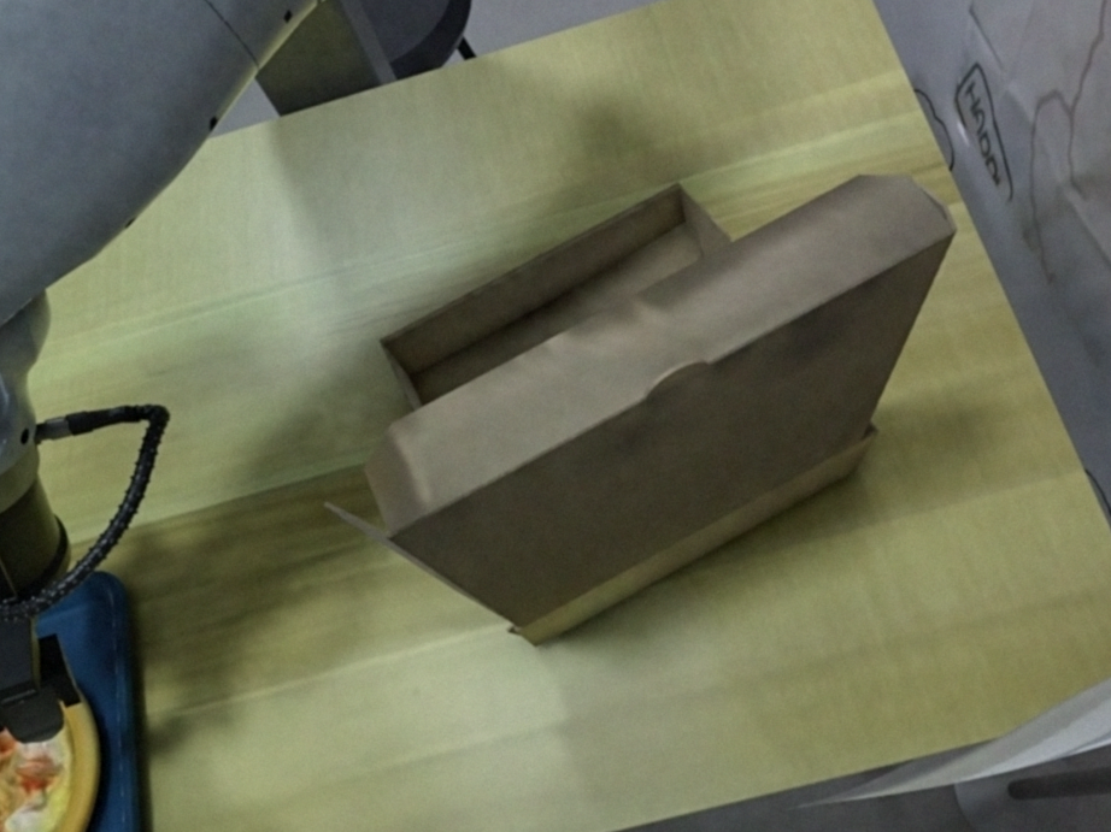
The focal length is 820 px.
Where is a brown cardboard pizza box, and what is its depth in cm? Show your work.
Location: (623, 424)
Endpoints: (374, 539), (953, 220)
Size in pixels = sqrt((953 - 374)**2 + (539 - 220)**2) = 661 px
True size ~ 22.1 cm
Depth = focal length * true size / size in pixels = 820 * 22.1 / 661 = 27.4 cm
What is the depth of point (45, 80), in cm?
25.3
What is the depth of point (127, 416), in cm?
38.0
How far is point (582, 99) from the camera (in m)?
0.664
